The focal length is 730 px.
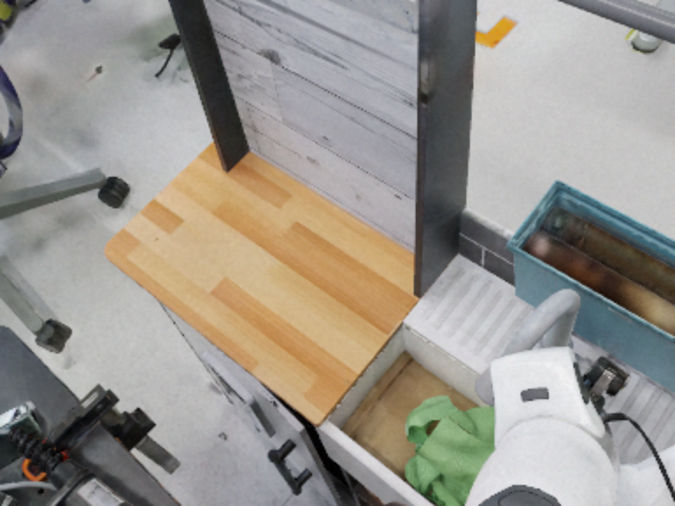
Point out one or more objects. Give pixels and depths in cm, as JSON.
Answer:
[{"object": "grey cabinet door", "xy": [253, 408], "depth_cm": 99.7}, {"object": "teal planter box", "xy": [625, 302], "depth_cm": 71.3}]

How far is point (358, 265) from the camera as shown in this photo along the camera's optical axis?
0.940 m

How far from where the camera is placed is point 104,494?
63.4 cm

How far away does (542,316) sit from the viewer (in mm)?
643

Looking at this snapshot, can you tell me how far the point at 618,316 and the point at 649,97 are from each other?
1.229 meters

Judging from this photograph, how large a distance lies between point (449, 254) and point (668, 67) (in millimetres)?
1210

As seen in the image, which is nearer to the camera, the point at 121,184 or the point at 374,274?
the point at 374,274

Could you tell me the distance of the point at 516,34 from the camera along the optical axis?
1.911m

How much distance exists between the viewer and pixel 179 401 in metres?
1.489

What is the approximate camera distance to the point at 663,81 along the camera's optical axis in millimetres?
1777

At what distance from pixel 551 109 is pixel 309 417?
1.203 metres

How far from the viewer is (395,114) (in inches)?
28.93

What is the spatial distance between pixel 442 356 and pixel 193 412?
29.35 inches

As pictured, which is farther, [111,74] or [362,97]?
[111,74]

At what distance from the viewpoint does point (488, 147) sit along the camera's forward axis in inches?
68.19

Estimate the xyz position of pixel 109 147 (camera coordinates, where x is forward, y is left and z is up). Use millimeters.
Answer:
(1863, 592, 273)

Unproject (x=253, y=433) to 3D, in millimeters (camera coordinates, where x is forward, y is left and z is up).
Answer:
(1440, 166, -354)

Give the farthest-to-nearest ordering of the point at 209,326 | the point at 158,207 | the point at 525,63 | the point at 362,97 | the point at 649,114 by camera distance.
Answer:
the point at 525,63 > the point at 649,114 > the point at 158,207 > the point at 209,326 > the point at 362,97
